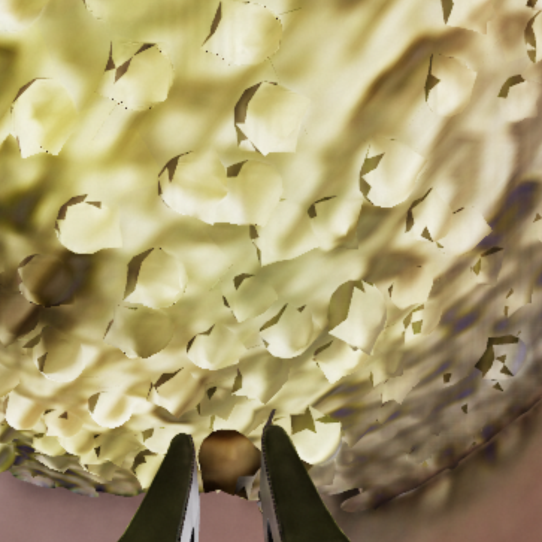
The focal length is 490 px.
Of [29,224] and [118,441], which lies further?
[118,441]

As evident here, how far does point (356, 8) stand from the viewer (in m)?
0.085

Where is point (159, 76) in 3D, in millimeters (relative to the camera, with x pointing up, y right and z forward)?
(32, -19, 76)

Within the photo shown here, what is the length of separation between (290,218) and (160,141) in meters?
0.030

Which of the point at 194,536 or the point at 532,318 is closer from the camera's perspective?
the point at 194,536

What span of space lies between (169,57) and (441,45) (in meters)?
0.059

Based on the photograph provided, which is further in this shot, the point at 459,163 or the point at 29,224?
the point at 459,163

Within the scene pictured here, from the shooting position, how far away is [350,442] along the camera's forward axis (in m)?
0.168

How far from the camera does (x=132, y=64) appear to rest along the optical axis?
2.83 inches

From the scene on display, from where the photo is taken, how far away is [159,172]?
90mm

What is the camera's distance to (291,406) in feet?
0.484

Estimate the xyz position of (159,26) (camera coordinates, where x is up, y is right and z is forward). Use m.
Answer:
(0.043, -0.019, 0.077)

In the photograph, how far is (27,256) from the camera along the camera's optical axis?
0.094m

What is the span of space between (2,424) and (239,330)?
0.305ft

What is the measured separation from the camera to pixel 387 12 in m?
0.087

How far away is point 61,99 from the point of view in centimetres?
7.6

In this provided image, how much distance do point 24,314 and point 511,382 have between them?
0.164m
